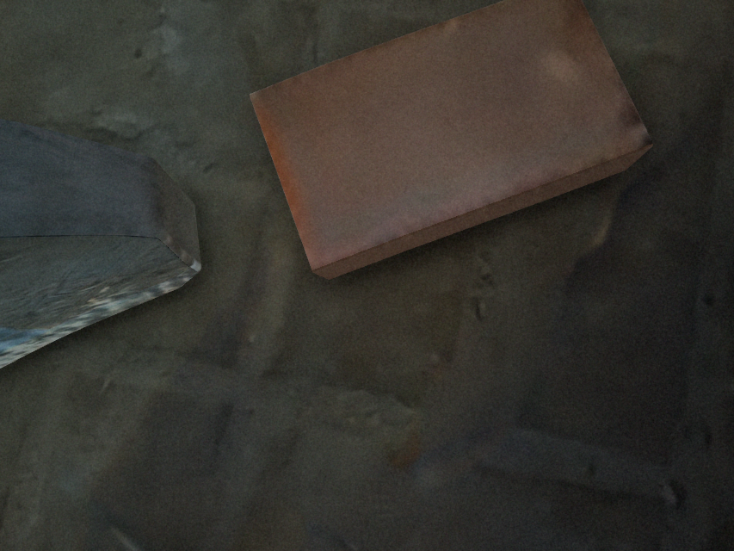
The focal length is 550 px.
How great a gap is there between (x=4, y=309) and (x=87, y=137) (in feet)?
0.398

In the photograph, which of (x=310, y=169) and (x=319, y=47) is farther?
(x=319, y=47)

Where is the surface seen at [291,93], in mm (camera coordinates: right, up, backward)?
(-32, 78, -238)

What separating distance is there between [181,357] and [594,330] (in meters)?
0.205

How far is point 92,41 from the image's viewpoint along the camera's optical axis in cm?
31.4

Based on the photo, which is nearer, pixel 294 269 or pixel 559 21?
pixel 559 21

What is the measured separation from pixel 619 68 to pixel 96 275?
0.260 metres

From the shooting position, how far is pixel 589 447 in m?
0.254

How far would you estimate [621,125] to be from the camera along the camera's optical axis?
0.219m

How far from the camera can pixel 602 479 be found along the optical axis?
25.2 cm

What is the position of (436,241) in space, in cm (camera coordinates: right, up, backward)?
(3.5, 1.7, -27.4)

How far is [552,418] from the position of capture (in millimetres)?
258

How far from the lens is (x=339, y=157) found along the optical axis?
0.231 m

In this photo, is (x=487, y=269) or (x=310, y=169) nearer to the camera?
(x=310, y=169)

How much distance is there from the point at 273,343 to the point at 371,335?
5.0 cm

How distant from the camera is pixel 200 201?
0.967 feet

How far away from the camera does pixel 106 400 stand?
290 millimetres
